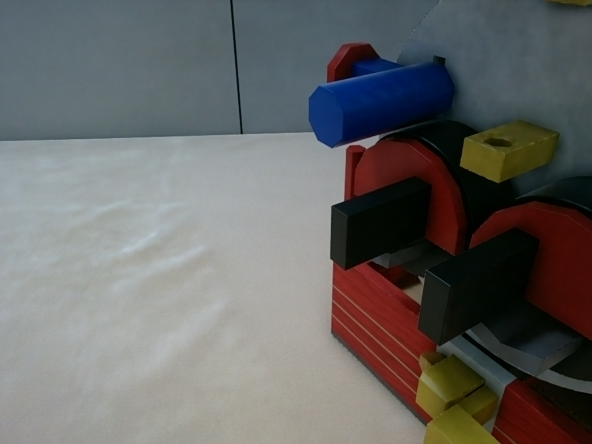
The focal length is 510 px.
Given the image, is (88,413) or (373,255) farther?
(88,413)

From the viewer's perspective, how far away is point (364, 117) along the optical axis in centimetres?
13.4

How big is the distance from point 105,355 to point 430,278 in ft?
0.62

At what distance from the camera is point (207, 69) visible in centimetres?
45.7

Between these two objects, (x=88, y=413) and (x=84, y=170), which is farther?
(x=84, y=170)

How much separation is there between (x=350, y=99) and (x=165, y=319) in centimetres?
17.7

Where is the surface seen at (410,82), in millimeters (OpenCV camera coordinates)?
(32, -39, 142)

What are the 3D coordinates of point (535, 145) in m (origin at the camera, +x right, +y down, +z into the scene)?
(0.058, -0.019, 0.123)

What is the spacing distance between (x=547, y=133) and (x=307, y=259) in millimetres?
194

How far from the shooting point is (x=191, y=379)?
9.05 inches

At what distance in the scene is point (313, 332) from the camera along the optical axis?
0.25m

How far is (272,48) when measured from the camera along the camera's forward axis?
1.475ft

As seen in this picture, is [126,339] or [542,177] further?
[126,339]

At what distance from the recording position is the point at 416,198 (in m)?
0.14

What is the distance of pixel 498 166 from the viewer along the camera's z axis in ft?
0.39

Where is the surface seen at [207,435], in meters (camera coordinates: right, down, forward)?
(-0.036, 0.087, 0.205)

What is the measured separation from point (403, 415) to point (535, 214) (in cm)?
12.8

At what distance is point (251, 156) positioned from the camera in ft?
1.43

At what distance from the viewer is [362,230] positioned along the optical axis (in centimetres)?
13.0

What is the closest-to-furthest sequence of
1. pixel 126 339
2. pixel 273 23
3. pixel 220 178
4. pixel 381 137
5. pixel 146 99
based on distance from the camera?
pixel 381 137, pixel 126 339, pixel 220 178, pixel 273 23, pixel 146 99

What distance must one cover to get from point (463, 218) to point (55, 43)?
0.43 m

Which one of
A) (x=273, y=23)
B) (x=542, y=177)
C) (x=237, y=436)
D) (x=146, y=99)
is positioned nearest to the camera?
(x=542, y=177)

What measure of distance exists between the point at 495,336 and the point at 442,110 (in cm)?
6.8
